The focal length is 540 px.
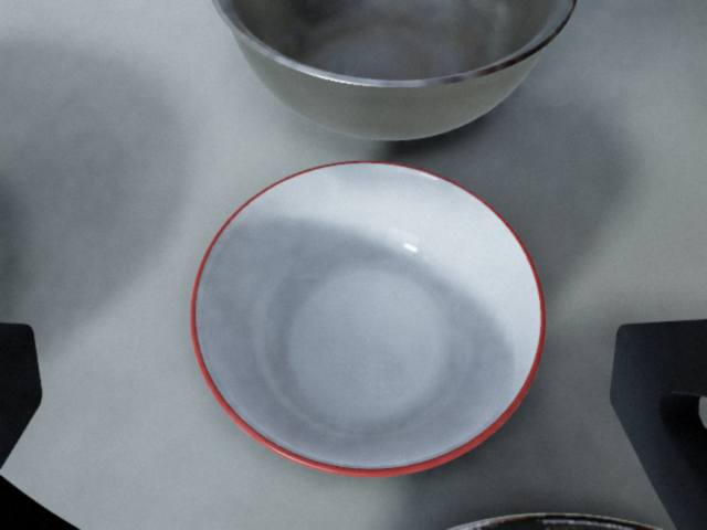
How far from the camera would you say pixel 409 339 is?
6.15 inches

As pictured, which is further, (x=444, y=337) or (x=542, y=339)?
(x=444, y=337)

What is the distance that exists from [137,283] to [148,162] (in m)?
0.052

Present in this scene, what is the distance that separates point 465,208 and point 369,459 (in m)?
0.071

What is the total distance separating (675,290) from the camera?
171 mm

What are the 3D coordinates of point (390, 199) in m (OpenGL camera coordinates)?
(0.011, 0.019, -0.160)

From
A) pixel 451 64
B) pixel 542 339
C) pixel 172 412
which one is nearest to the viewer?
pixel 542 339

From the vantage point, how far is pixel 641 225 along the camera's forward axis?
0.184 meters

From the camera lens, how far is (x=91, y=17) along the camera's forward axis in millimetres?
246

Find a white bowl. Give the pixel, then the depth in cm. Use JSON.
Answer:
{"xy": [430, 340], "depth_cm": 15.6}

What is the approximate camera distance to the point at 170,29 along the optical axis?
24.1 cm

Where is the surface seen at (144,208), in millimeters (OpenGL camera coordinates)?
(-73, 20, -188)

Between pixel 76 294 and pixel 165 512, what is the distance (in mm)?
74

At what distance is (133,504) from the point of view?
0.452 feet

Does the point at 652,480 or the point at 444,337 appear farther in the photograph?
the point at 444,337

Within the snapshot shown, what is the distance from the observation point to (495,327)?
0.482 feet

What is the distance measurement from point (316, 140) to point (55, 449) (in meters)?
0.131

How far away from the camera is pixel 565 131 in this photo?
20.7 cm
